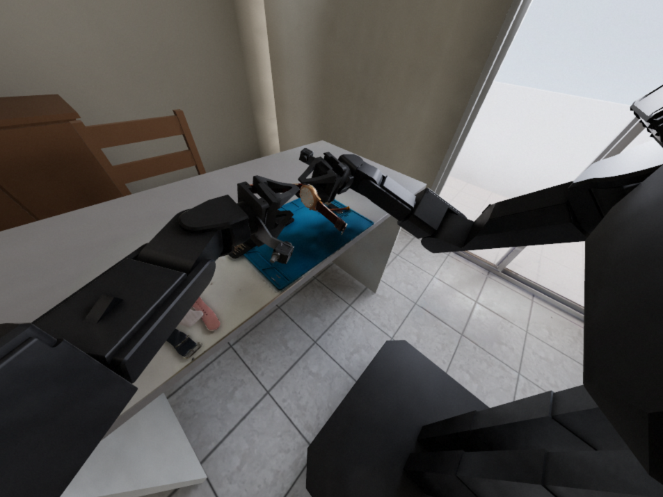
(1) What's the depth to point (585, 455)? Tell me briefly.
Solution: The depth is 233 mm.
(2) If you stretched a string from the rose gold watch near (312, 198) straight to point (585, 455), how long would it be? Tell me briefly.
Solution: I'd say 521 mm.
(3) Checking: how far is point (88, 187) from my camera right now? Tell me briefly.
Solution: I'd estimate 1302 mm.
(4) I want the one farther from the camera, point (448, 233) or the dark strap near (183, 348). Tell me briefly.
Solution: The more distant is point (448, 233).
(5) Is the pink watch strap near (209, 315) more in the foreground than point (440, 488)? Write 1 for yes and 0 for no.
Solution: 1
